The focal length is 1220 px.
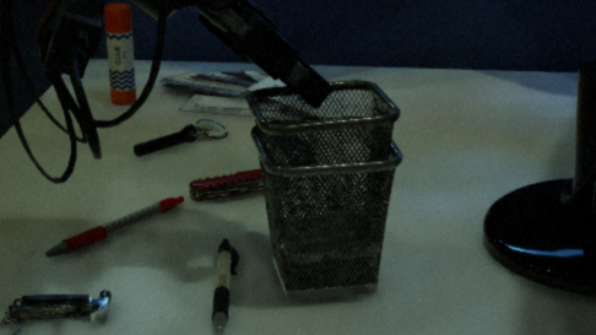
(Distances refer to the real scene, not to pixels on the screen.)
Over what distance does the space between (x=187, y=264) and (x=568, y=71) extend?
64.6 centimetres

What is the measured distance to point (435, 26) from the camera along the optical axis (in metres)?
1.410

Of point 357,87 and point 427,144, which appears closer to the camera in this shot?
point 357,87

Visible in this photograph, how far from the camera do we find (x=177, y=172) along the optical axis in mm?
1121

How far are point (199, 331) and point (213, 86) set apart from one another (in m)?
0.507

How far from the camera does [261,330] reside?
0.847 m

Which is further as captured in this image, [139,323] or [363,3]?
[363,3]

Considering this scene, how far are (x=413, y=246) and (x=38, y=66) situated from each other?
669mm

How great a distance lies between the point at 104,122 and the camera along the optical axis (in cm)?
81.6

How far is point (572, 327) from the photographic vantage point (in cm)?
84.5

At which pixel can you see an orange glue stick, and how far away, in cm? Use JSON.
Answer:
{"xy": [123, 73], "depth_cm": 128.3}

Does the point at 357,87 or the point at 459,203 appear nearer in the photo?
the point at 357,87

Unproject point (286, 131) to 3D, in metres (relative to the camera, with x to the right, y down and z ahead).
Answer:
(-0.008, -0.024, 0.820)

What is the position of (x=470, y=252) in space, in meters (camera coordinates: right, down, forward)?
(0.136, 0.067, 0.959)

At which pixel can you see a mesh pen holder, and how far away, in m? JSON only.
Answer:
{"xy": [293, 285], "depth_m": 0.903}

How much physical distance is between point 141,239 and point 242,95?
13.93 inches

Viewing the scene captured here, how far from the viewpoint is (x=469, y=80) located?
1.374m

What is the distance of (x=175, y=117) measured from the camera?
126.3 centimetres

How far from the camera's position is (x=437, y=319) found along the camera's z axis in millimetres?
858
